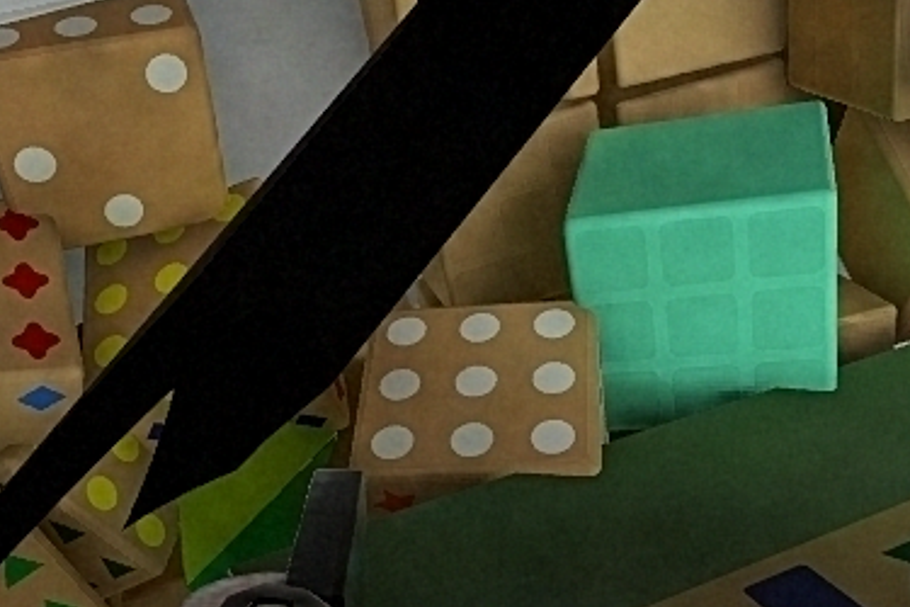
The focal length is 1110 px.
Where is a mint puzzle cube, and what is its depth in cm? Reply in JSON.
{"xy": [692, 236], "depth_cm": 24.6}
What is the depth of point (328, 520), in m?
0.139
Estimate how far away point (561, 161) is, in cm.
31.9
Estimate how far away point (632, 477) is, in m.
0.234
